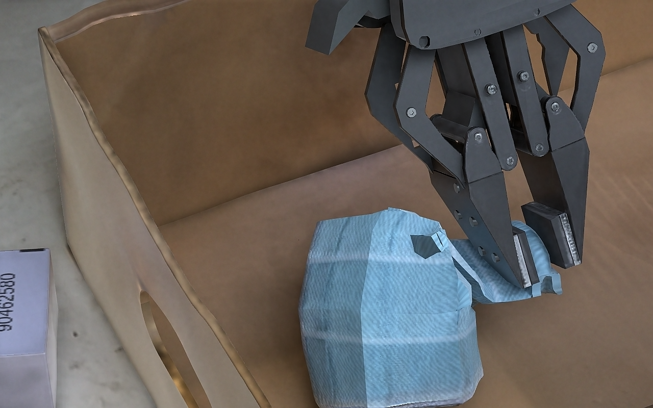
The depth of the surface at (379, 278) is 82cm.
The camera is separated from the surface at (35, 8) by 105cm.
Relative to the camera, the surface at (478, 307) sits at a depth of 90cm.
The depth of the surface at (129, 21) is 87cm.
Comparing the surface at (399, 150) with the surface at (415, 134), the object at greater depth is the surface at (399, 150).
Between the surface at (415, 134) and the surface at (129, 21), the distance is 13cm.
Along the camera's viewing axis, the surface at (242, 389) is 74cm out.
